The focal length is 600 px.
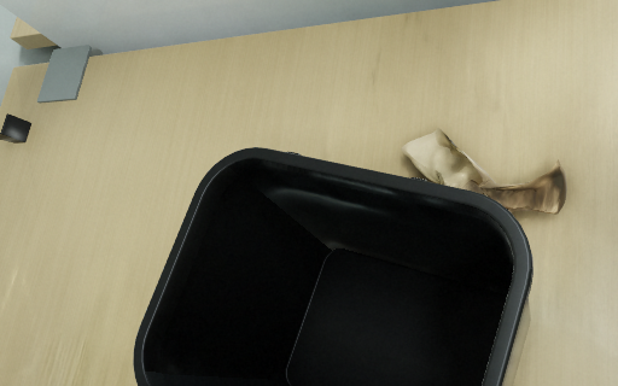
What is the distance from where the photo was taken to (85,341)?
54.7 cm

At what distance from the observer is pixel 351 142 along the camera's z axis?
1.648 ft

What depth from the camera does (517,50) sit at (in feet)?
1.539

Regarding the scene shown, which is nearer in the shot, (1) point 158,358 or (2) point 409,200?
(2) point 409,200

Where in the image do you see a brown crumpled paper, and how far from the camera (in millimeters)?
(441, 162), 445 millimeters

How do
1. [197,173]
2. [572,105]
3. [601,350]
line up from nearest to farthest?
[601,350]
[572,105]
[197,173]

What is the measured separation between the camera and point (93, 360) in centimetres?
53.6

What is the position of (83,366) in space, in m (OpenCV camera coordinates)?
(-0.203, 0.156, 0.538)

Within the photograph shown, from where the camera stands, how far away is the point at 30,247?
2.028ft

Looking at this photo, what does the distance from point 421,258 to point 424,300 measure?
0.136 ft

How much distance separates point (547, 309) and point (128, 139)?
0.428m

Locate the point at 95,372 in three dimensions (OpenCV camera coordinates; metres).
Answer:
(-0.189, 0.159, 0.530)

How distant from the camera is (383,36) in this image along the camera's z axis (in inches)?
20.71

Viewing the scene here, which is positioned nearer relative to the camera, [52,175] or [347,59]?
[347,59]

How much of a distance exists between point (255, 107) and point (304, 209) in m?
0.186

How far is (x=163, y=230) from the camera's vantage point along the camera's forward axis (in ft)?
1.816

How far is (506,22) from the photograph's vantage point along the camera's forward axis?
0.481 m

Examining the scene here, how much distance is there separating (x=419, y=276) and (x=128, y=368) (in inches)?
10.50
